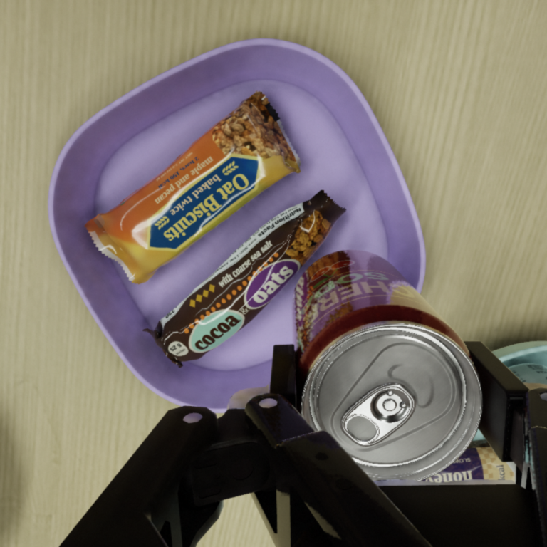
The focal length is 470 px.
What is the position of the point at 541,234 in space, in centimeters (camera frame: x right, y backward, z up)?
(15.8, -27.7, 2.3)

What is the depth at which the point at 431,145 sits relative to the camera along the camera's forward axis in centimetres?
26.6

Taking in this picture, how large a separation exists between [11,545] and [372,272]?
33.8 centimetres

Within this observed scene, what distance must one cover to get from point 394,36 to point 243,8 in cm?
8.3

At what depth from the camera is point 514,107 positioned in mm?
261

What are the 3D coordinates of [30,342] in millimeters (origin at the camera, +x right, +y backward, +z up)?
(-156, -300, -44)

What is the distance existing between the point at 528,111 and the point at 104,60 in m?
0.237

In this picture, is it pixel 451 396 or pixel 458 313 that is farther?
pixel 458 313

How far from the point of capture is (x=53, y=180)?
24.4 centimetres

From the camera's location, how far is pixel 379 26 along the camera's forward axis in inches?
9.94

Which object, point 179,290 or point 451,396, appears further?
point 179,290

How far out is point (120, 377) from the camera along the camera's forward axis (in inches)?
11.97

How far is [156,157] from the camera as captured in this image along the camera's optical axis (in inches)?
10.52

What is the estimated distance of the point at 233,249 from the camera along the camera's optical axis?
277 mm

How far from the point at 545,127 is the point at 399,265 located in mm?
111

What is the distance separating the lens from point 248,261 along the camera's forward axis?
25.2cm

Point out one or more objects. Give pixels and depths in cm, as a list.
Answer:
- orange granola bar (158, 219): 25.0 cm
- snack bar (283, 256): 24.5 cm

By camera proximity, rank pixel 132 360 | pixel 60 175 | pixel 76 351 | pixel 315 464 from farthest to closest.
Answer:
pixel 76 351 > pixel 132 360 > pixel 60 175 > pixel 315 464
